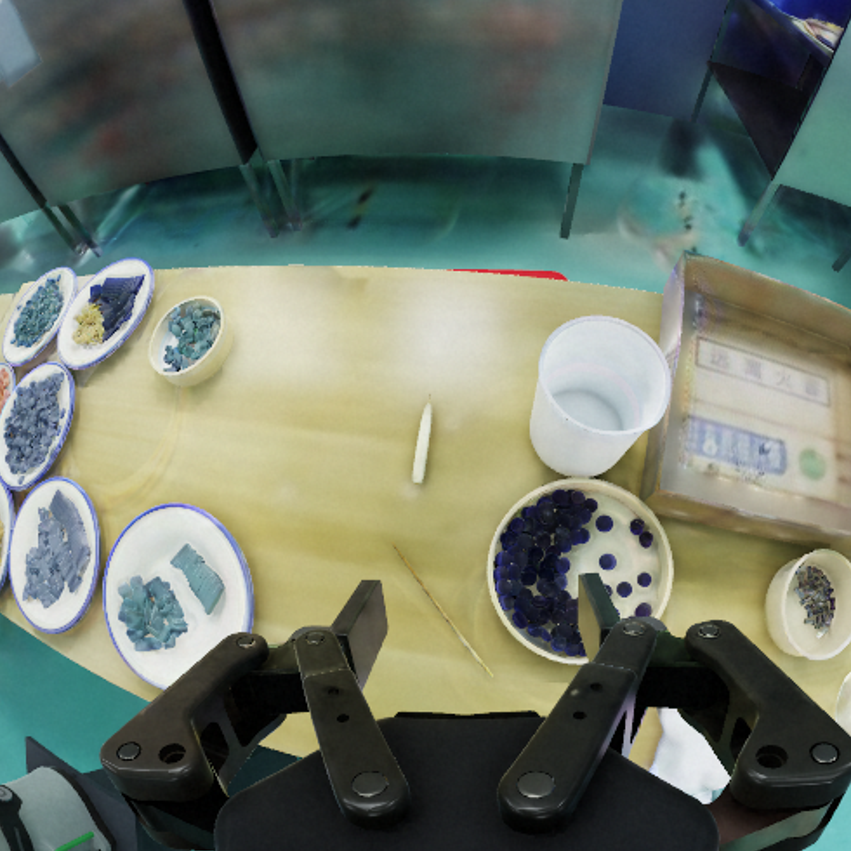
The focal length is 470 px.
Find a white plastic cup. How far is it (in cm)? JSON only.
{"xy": [601, 393], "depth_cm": 51.4}
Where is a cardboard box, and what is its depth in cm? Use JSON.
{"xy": [773, 377], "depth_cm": 52.9}
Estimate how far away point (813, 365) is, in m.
0.537
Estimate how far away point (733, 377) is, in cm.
52.8
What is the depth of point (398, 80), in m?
1.033
